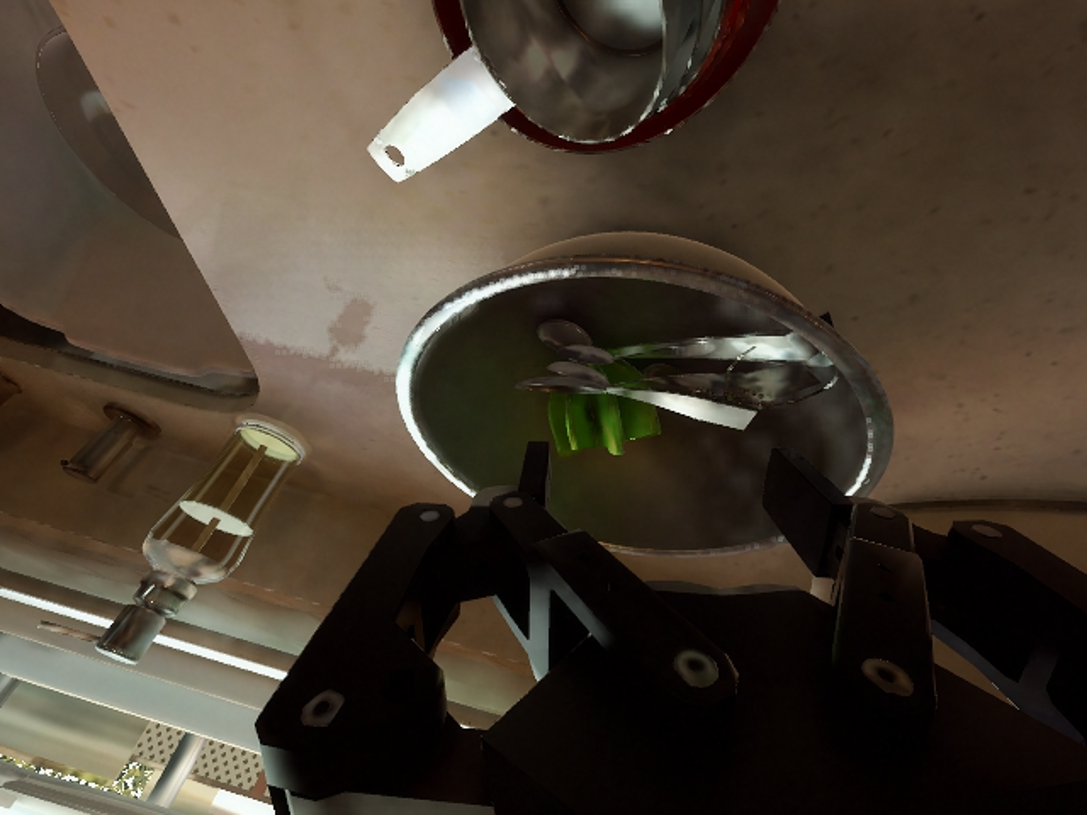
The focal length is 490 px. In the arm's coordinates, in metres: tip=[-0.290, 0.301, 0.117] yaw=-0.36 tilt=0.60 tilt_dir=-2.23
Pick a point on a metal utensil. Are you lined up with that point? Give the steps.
Metal utensil: pixel (753, 347)
Spot straight below the gripper: (673, 283)
Error right in the image ≈ 0.031 m
Error up in the image ≈ 0.012 m (measured parallel to the ground, though from here the point appears below the landing spot)
Image right, in the arm's axes = (cos(yaw), sin(yaw)) = (cos(-0.36), sin(-0.36)) = (0.936, -0.352)
Image up, in the arm's axes = (-sin(yaw), cos(yaw)) = (0.352, 0.936)
Move = error right × image right + error up × image up = 0.031 × (0.936, -0.352) + 0.012 × (0.352, 0.936) = (0.033, 0.000) m
Target = tip + move = (-0.290, 0.301) + (0.033, 0.000) = (-0.257, 0.301) m
Length of the move = √(0.033² + 0.000²) = 0.033 m
Lined up (within 0.02 m)? 0.033 ≥ 0.02, so no
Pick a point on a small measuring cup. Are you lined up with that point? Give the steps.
Small measuring cup: pixel (544, 60)
Spot straight below the gripper: (673, 283)
Error right in the image ≈ -0.051 m
Error up in the image ≈ 0.095 m
Image right, in the arm's axes = (cos(yaw), sin(yaw)) = (cos(-0.36), sin(-0.36)) = (0.936, -0.352)
Image up, in the arm's axes = (-sin(yaw), cos(yaw)) = (0.352, 0.936)
Move = error right × image right + error up × image up = -0.051 × (0.936, -0.352) + 0.095 × (0.352, 0.936) = (-0.014, 0.107) m
Target = tip + move = (-0.290, 0.301) + (-0.014, 0.107) = (-0.304, 0.408) m
Length of the move = √((-0.014)² + 0.107²) = 0.108 m
Lined up (within 0.02 m)? 0.108 ≥ 0.02, so no
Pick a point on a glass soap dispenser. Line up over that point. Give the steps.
Glass soap dispenser: pixel (196, 540)
Spot straight below the gripper: (673, 283)
Error right in the image ≈ -0.307 m
Error up in the image ≈ -0.207 m
Image right, in the arm's axes = (cos(yaw), sin(yaw)) = (cos(-0.36), sin(-0.36)) = (0.936, -0.352)
Image up, in the arm's axes = (-sin(yaw), cos(yaw)) = (0.352, 0.936)
Move = error right × image right + error up × image up = -0.307 × (0.936, -0.352) + (-0.207) × (0.352, 0.936) = (-0.360, -0.086) m
Target = tip + move = (-0.290, 0.301) + (-0.360, -0.086) = (-0.650, 0.215) m
Length of the move = √((-0.360)² + (-0.086)²) = 0.370 m
Lined up before the move (within 0.02 m)? 0.370 ≥ 0.02, so no
